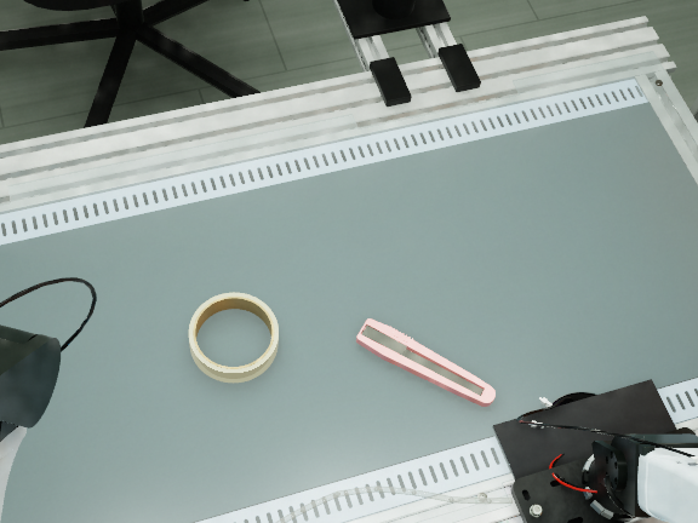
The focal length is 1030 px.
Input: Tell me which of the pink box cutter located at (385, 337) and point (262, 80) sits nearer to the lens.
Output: the pink box cutter located at (385, 337)
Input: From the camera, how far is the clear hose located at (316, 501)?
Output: approx. 0.97 m
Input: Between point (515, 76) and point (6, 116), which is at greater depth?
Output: point (6, 116)
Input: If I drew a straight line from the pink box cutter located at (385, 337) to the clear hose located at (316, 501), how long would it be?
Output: approx. 0.19 m
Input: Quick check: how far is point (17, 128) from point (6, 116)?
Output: approx. 0.04 m
